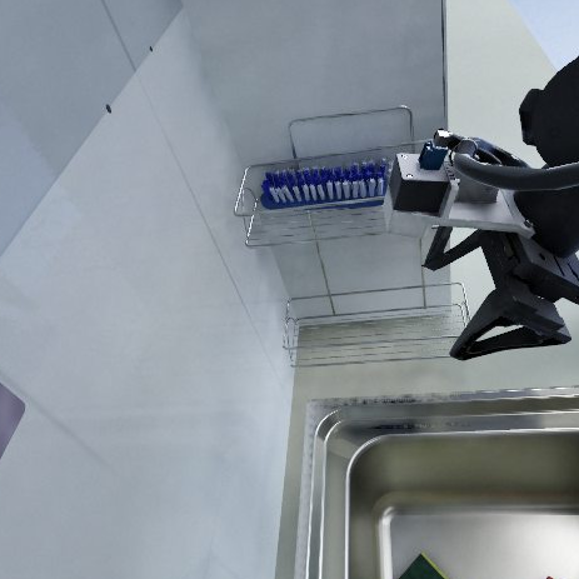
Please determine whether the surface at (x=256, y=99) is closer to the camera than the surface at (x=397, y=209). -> No.
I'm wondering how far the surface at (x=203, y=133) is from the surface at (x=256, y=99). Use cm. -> Somewhere around 9cm.
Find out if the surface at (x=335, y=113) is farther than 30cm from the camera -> Yes.
